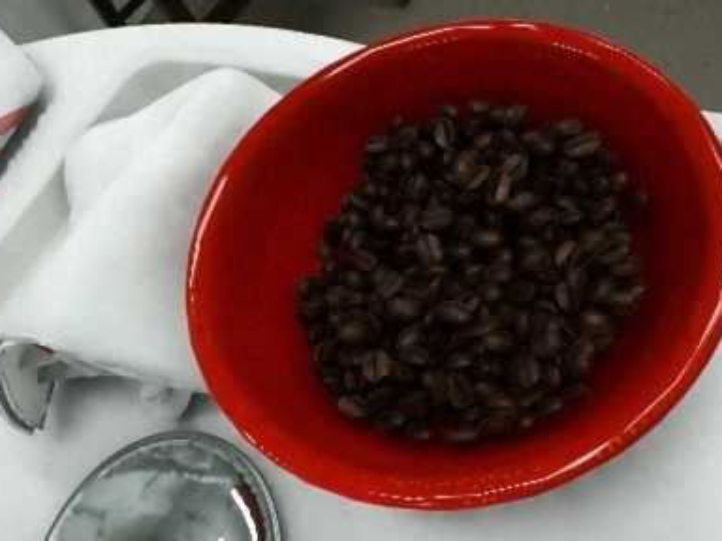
<question>At what distance from the camera does the point at 247,502 appear in metres?</question>
<answer>Close to 0.197 meters.</answer>
<question>At what distance from the camera does the point at 55,77 appear in metres?</question>
<answer>Close to 0.376 meters.</answer>
<question>At what distance from the camera does the point at 461,370 appear in metres?</question>
<answer>Close to 0.186 meters.</answer>
<question>At what distance from the camera does the point at 565,89 appear in metres?</question>
<answer>Close to 0.195 meters.</answer>
